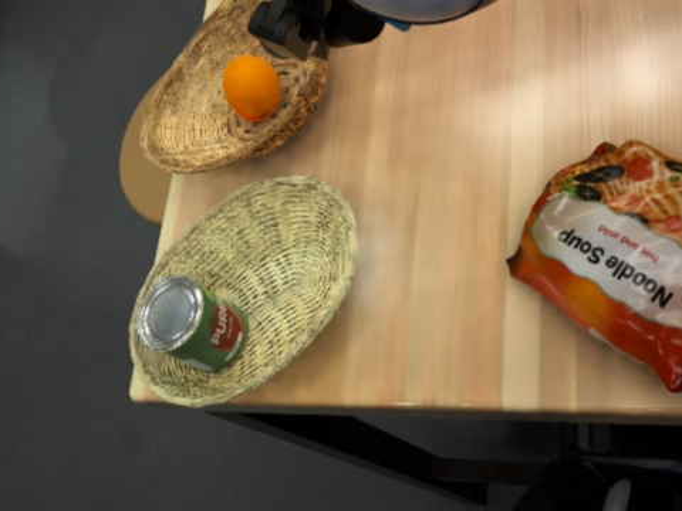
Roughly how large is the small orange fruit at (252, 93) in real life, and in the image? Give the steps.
Real span ≈ 6.3 cm
Edges: (252, 55), (252, 121)
Span in pixels = 121 - 55 = 66 px
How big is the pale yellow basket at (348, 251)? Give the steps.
Real span ≈ 23.9 cm
Edges: (146, 387), (340, 193)
Span in pixels = √((340 - 146)² + (387 - 193)²) = 274 px
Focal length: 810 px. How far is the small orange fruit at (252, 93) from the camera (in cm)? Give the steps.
Distance = focal length · real span / span in pixels = 810 · 6.3 / 66 = 77.3 cm
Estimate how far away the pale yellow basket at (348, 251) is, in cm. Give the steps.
Distance = focal length · real span / span in pixels = 810 · 23.9 / 274 = 70.7 cm
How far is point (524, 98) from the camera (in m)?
0.69
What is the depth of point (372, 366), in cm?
66.1
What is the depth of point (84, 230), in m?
2.37
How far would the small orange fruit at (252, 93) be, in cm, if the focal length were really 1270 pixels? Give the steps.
Distance = focal length · real span / span in pixels = 1270 · 6.3 / 66 = 121.2 cm
